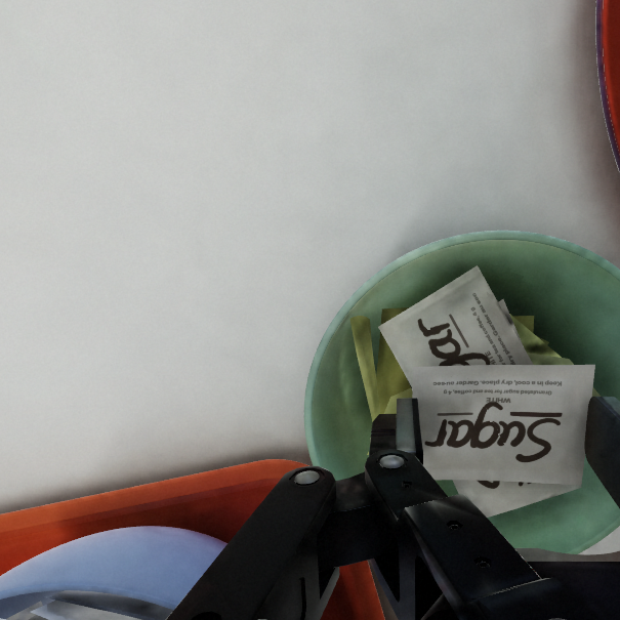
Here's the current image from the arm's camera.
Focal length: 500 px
**Question:** If I'm looking through this camera, how far away is the point at [302, 611] (inches)? Format: JSON
**Answer:** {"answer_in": 3.5}

**Question:** Depth-wise, which is further back, the white packet at [512, 430] or the point at [543, 69]? Format: JSON
**Answer:** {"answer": "point at [543, 69]"}

**Question:** Depth to the point at [573, 84], please. Give it in inches. Format: JSON
**Answer:** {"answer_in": 6.9}

**Question:** Tell me the distance from the camera to the point at [437, 292]. Give it in inches. Format: JSON
**Answer:** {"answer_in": 6.4}

**Question:** Camera-to-point at [230, 145] range (inches)? Format: JSON
**Answer:** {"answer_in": 7.9}

**Question:** Taking 11 inches as the threshold, is the point at [579, 271] beyond it from the camera? Format: JSON
**Answer:** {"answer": false}

**Question:** Please report the distance between the lens and the point at [581, 462]. Give it in inches. Format: JSON
**Answer:** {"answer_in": 5.6}

